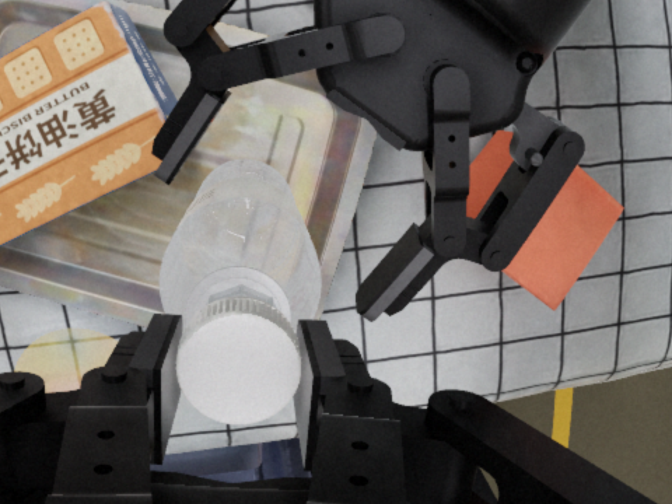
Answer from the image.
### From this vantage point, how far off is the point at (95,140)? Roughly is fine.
About 30 cm.

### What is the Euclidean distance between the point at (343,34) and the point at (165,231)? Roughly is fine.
About 22 cm.

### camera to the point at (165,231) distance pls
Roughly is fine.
About 37 cm.

